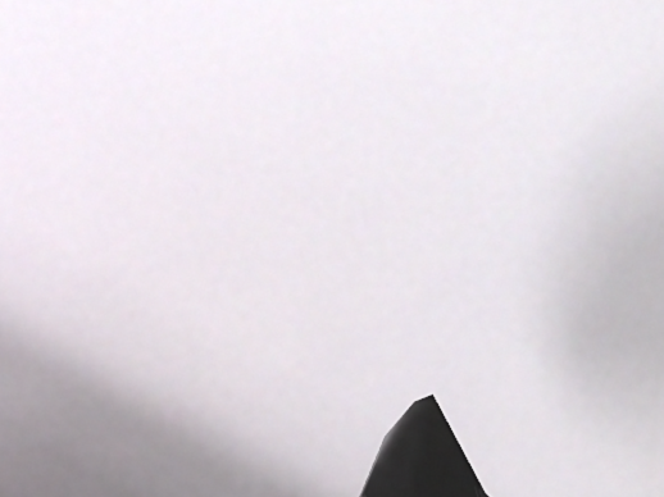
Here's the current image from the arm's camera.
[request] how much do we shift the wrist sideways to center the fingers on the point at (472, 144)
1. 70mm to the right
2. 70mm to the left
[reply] 1.
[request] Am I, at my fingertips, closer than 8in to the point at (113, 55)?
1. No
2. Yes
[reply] 2.
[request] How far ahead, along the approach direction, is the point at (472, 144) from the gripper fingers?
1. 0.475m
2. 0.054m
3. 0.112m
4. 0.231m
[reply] 3.
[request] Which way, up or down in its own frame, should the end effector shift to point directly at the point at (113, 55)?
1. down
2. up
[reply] 2.
